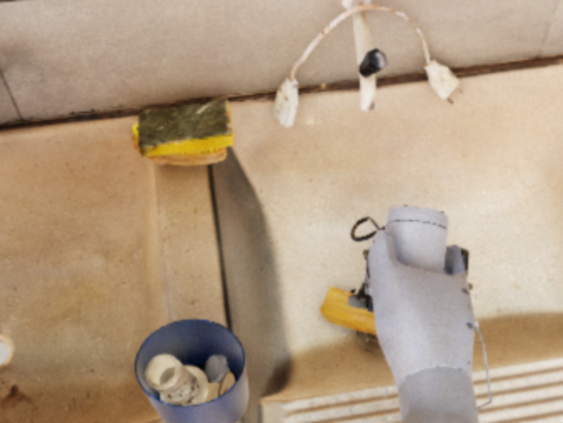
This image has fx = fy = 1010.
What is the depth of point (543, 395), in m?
1.280
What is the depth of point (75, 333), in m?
1.485
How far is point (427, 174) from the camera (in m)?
1.549
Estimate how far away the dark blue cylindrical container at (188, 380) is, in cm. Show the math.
True size ≈ 10.8 cm
Endpoints: (150, 400), (244, 353)
Apparent size = √((244 - 150)² + (400 - 353)²) = 105 px
Distance = focal length · true size / apparent size = 1010 · 10.8 / 105 = 103.9 cm
